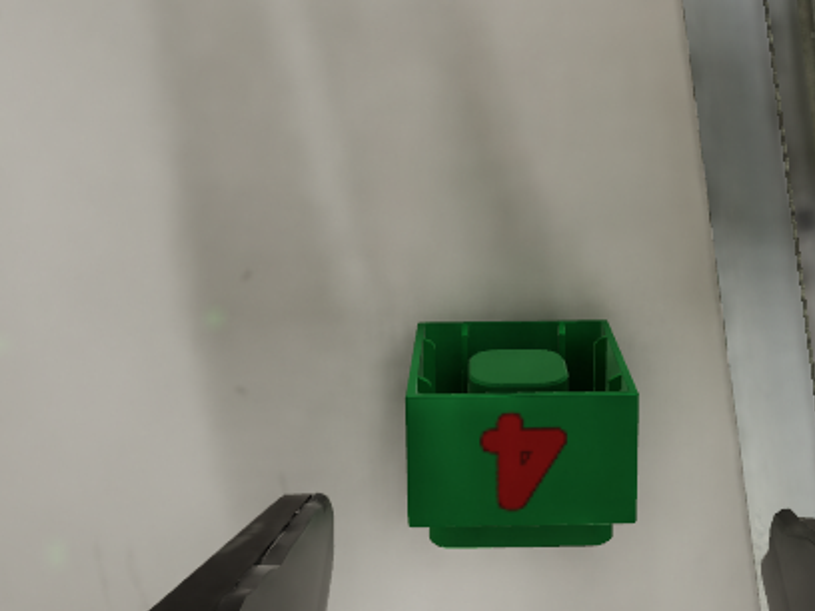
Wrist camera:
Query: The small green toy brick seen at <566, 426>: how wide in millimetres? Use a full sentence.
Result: In reality, the small green toy brick seen at <566, 426> is 32 mm wide.
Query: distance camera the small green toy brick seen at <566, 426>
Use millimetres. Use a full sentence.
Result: The z-distance from the camera to the small green toy brick seen at <566, 426> is 133 mm.
